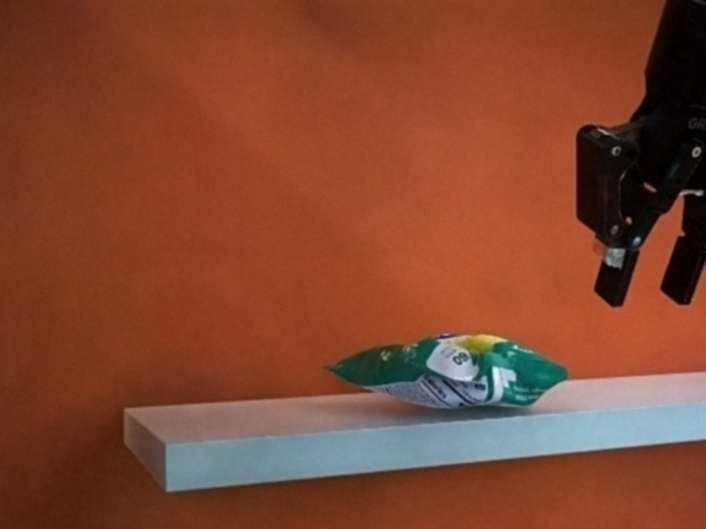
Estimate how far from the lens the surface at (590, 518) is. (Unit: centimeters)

84.6

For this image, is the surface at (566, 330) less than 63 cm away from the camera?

no

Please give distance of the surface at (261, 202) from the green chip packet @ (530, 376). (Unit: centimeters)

25.9

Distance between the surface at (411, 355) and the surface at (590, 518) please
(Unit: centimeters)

35.2

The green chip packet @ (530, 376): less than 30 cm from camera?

no

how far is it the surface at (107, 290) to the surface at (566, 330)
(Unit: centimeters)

40.8

